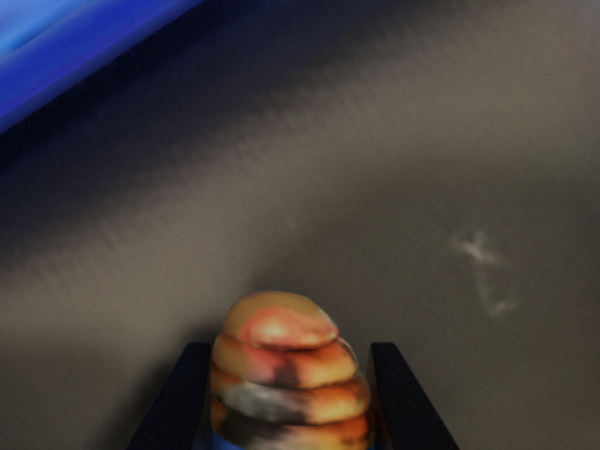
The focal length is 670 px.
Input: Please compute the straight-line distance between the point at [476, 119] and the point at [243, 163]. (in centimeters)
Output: 5.2 centimetres
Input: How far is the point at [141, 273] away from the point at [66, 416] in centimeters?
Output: 3.5 centimetres
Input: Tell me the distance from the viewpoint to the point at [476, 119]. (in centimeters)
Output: 14.7 centimetres
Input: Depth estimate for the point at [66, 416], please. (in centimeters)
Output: 14.5 centimetres
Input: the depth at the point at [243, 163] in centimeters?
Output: 14.7 centimetres
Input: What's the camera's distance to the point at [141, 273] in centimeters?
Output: 14.6 centimetres
